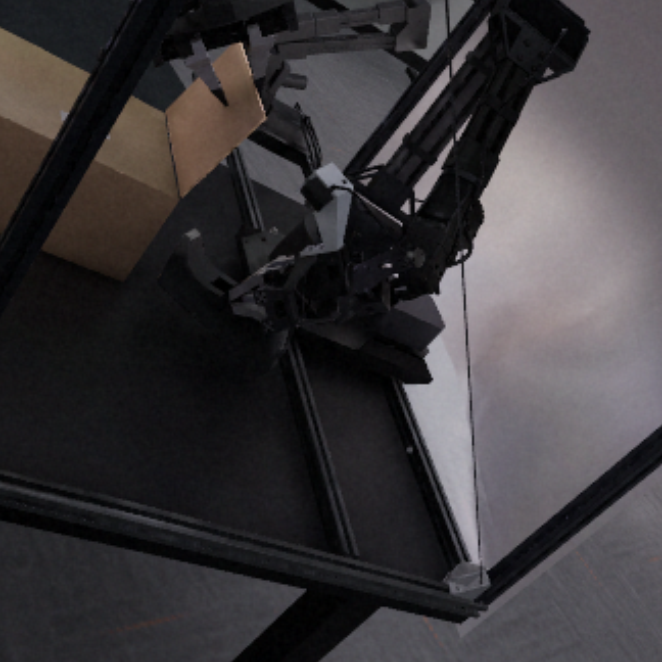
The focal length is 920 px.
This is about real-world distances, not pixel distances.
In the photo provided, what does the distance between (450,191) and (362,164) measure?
0.558 metres

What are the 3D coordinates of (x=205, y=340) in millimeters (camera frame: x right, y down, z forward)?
(-141, 10, 1024)

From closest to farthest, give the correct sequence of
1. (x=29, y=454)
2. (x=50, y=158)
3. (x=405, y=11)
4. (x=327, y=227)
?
(x=50, y=158)
(x=29, y=454)
(x=327, y=227)
(x=405, y=11)

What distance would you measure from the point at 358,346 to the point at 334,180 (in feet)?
0.992

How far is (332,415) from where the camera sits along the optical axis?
1.074 metres

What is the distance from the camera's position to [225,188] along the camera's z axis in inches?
52.76

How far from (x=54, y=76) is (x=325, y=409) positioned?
0.474 meters

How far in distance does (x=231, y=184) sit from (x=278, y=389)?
17.12 inches

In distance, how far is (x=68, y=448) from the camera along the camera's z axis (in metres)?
0.776

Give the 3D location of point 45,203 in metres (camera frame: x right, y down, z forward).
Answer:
(-0.168, -0.075, 0.539)

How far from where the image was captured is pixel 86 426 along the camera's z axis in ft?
2.656

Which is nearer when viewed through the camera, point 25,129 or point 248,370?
point 25,129

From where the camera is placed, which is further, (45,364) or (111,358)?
(111,358)

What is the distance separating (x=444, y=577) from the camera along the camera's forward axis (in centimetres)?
98.0

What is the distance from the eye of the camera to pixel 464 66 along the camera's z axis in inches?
40.97

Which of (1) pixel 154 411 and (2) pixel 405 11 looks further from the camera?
(2) pixel 405 11

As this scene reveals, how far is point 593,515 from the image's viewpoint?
88.1 cm

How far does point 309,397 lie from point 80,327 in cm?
27.1

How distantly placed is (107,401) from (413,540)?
1.214 ft

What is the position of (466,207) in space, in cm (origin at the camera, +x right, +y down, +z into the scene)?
(13.3, -12.1, 90.5)

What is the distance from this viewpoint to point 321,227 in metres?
0.894

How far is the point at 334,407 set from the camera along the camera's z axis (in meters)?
1.090

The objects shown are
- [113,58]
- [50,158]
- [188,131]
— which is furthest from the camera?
[188,131]
